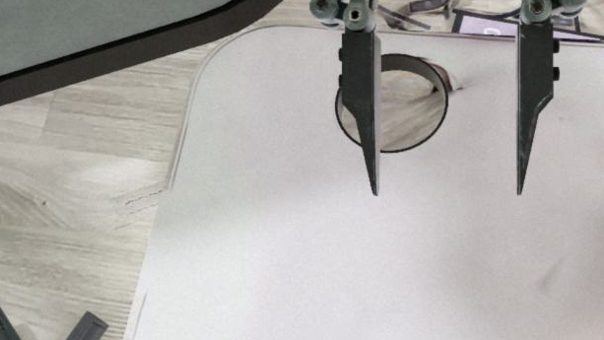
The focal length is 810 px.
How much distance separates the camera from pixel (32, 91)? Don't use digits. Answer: eight hundred seventy-two millimetres
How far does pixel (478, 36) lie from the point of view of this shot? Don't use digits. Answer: five hundred seventy-six millimetres
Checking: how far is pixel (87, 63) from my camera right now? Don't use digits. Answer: eight hundred fifty-one millimetres
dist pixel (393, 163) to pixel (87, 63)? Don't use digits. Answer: four hundred thirty millimetres
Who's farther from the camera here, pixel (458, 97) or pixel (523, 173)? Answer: pixel (458, 97)
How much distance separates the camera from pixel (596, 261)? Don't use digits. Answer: four hundred ninety-seven millimetres
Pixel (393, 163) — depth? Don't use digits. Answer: five hundred forty-nine millimetres
